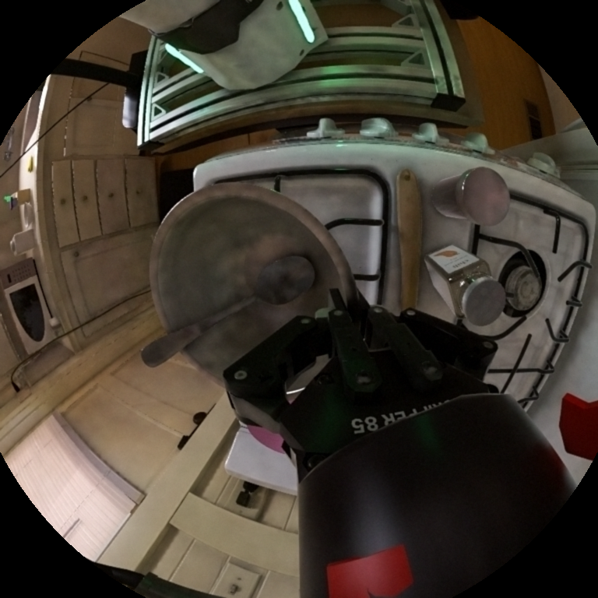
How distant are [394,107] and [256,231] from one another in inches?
9.62

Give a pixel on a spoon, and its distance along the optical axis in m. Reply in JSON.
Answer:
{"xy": [295, 280], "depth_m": 0.229}

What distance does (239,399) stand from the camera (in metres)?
0.08

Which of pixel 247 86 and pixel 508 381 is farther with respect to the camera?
pixel 508 381

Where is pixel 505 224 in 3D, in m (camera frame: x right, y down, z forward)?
(0.262, -0.094, 0.200)

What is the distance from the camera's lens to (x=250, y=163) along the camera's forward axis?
23.9 centimetres

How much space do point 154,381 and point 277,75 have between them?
117.1 cm

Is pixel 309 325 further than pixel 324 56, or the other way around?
pixel 324 56

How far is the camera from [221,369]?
210 mm

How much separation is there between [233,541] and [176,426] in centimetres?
52.1

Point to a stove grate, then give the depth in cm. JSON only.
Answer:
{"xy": [376, 276], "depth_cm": 23.0}

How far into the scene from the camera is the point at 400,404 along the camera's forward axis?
0.07m

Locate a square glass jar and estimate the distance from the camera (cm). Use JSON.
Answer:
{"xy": [452, 272], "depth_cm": 15.7}

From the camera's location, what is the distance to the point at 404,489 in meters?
0.03

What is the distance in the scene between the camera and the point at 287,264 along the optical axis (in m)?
0.22

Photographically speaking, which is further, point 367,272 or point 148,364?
point 367,272

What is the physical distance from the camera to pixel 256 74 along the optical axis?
0.17 m

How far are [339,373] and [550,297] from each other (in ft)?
1.28

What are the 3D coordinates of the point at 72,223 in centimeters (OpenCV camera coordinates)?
(-116.4, -39.1, 73.6)

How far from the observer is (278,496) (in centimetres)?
38.9

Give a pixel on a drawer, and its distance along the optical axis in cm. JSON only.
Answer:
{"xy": [139, 174], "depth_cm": 111.5}
